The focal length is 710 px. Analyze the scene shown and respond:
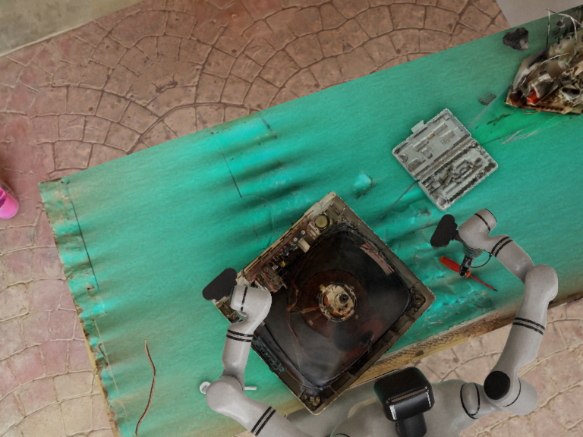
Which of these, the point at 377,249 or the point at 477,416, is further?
the point at 377,249

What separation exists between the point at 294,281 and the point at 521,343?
0.638 metres

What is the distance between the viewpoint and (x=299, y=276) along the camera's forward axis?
1956 millimetres

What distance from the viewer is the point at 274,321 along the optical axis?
1.949 meters

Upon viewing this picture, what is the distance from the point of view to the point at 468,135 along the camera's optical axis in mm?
2260

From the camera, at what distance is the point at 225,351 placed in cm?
156.2

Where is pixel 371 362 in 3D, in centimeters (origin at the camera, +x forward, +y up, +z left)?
(200.6, -40.7, -22.7)

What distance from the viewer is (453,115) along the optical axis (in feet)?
7.439

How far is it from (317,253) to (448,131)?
62.7cm

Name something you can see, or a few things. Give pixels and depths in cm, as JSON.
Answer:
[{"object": "grey socket case", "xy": [431, 144], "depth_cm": 225.4}, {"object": "electronic scrap", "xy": [550, 70], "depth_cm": 234.2}, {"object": "dark bracket", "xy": [258, 342], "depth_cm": 196.9}, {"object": "brown circuit board", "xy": [274, 266], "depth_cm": 194.8}]

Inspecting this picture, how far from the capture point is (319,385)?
197.1cm

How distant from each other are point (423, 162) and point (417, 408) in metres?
0.942

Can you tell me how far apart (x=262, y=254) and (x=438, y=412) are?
2.132 ft

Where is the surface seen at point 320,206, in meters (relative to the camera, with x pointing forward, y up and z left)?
(2.019, 0.034, -0.083)

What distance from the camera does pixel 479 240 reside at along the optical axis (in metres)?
1.705

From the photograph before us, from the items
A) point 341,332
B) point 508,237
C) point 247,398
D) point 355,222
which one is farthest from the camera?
point 355,222

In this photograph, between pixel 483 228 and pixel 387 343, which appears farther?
pixel 387 343

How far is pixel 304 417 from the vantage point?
2.484m
